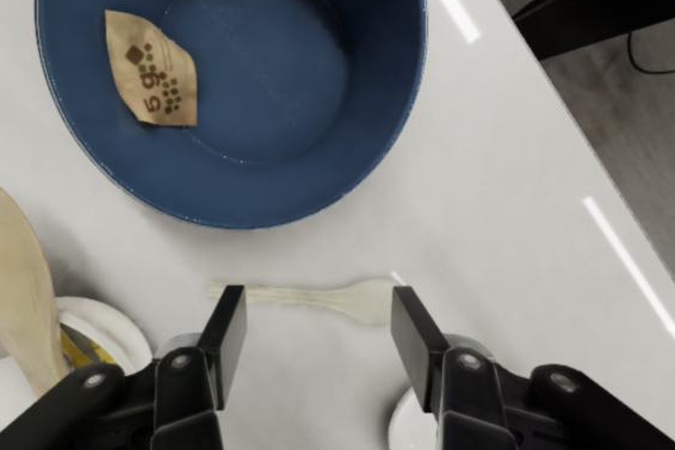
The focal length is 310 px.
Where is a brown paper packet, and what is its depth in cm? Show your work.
Pixel: (171, 71)
Endpoints: (150, 22), (150, 122)
Span in pixels = 122 - 22 = 100 px
True span: about 5.6 cm
Depth = focal length * true span / span in pixels = 310 * 5.6 / 100 = 17.4 cm
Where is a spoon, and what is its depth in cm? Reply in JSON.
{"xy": [365, 301], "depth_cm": 22.5}
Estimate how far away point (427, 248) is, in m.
0.226
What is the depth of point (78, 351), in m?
0.227
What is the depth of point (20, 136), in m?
0.218
